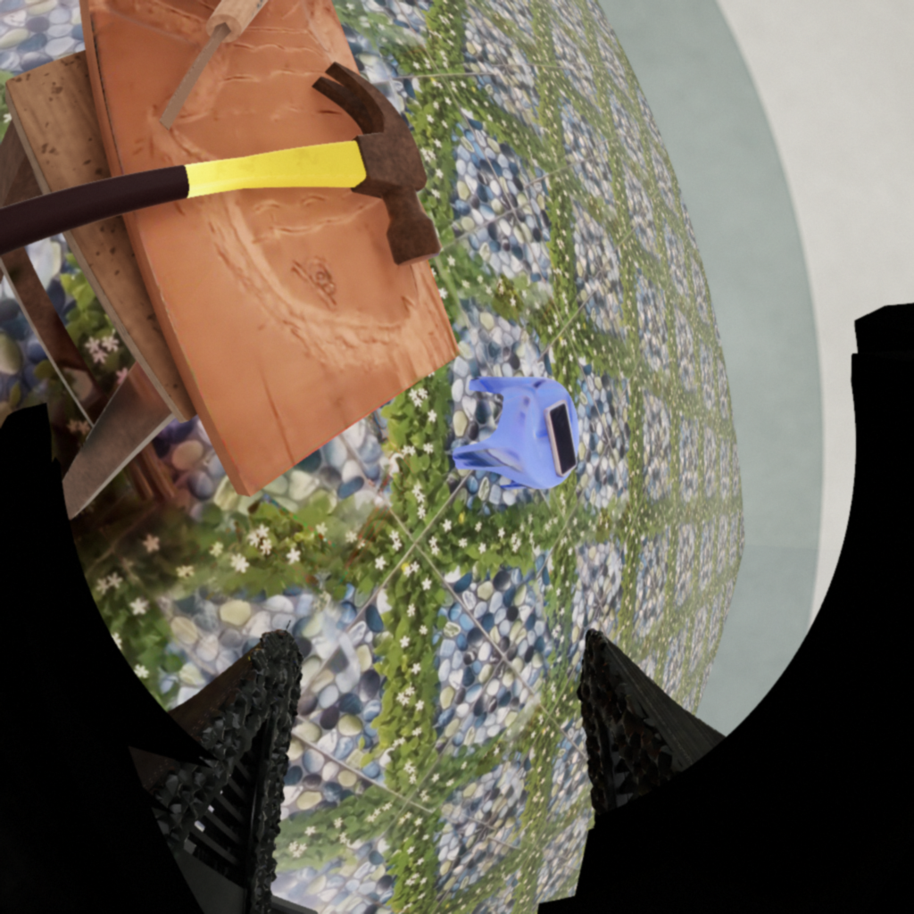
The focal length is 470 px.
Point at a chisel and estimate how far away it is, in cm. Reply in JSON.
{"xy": [242, 12], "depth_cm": 15.6}
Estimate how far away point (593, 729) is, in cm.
9.2
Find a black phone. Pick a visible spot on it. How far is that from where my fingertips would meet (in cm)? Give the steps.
Where the fingertips would meet: pixel (436, 654), depth ≈ 10.6 cm
Black phone: pixel (557, 431), depth ≈ 88.3 cm
Ahead = object depth - fingertip depth = 88.3 - 10.6 = 77.7 cm
Right of the fingertips ≈ 19.5 cm
Down from the fingertips ≈ -9.5 cm
Total distance = sqrt(ahead^2 + right^2 + down^2) = sqrt(77.7^2 + 19.5^2 + (-9.5)^2) = 80.7 cm
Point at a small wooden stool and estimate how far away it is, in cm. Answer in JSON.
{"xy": [103, 249], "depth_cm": 16.5}
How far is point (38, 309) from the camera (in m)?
0.233
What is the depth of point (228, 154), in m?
0.188
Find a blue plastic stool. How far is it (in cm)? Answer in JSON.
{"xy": [516, 454], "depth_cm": 83.7}
